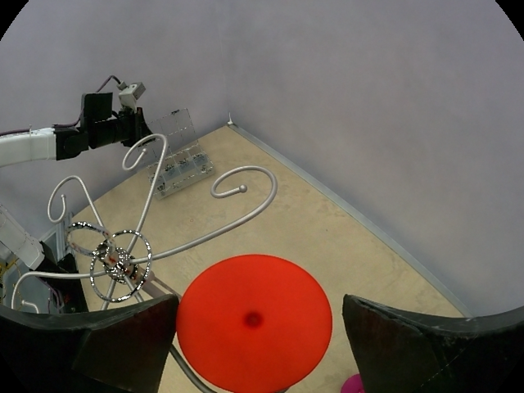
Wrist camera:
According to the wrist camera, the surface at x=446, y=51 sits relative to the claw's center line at 0.202 m up.
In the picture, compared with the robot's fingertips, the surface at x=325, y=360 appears lower.
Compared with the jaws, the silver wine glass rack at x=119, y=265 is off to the left.
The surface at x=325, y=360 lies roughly 0.363 m from the fingertips.
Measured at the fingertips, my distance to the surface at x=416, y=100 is 0.388 m.
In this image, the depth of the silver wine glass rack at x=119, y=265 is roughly 0.109 m.
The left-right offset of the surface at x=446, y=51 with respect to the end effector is 0.283 m right.
